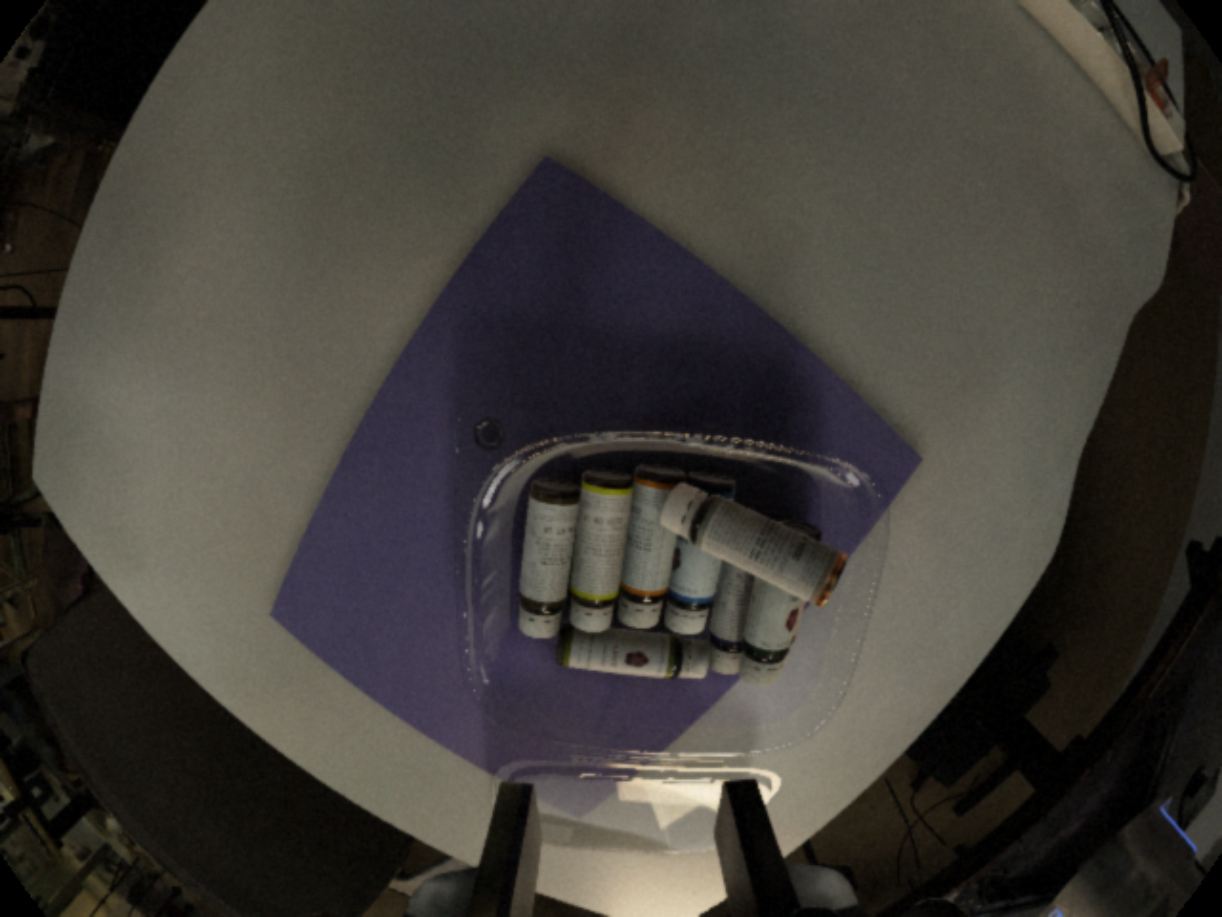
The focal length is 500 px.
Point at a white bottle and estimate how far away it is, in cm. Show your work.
Location: (632, 658)
Edges: (557, 643), (681, 658)
Apparent span = sqrt((681 - 557)**2 + (658 - 643)**2) = 125 px
Physical span ~ 6.3 cm
Distance from the camera = focal length * physical span / apparent span = 500 * 6.3 / 125 = 25.2 cm
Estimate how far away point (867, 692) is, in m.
0.27
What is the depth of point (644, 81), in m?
0.21
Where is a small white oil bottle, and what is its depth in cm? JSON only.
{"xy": [812, 570], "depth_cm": 17.7}
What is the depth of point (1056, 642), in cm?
106.7
